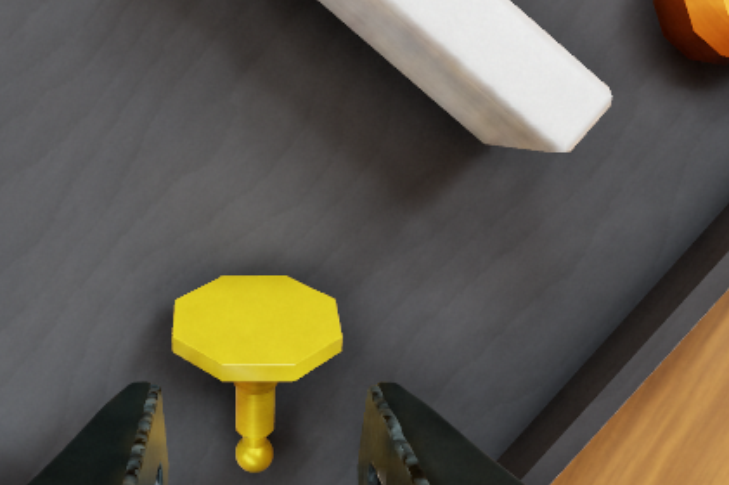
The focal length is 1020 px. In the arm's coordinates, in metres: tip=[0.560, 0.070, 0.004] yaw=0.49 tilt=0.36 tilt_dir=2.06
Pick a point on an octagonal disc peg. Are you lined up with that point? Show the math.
Octagonal disc peg: pixel (243, 333)
Spot straight below the gripper: (263, 405)
Error right in the picture ≈ -0.004 m
Error up in the picture ≈ 0.012 m
Picture right, in the arm's axes = (cos(yaw), sin(yaw)) = (cos(0.49), sin(0.49)) = (0.882, 0.471)
Picture up, in the arm's axes = (-sin(yaw), cos(yaw)) = (-0.471, 0.882)
Move = error right × picture right + error up × picture up = -0.004 × (0.882, 0.471) + 0.012 × (-0.471, 0.882) = (-0.009, 0.009) m
Goal = tip + move = (0.560, 0.070) + (-0.009, 0.009) = (0.551, 0.079) m
Length of the move = √((-0.009)² + 0.009²) = 0.013 m
Lined up (within 0.02 m)? 0.013 < 0.02, so yes
